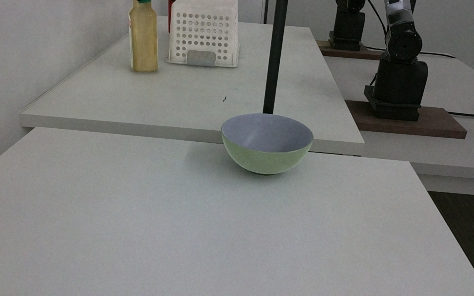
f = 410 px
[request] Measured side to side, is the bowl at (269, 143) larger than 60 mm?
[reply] Yes.
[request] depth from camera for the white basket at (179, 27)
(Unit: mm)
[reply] 1190
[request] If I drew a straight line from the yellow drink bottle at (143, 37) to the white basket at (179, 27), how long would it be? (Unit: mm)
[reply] 280
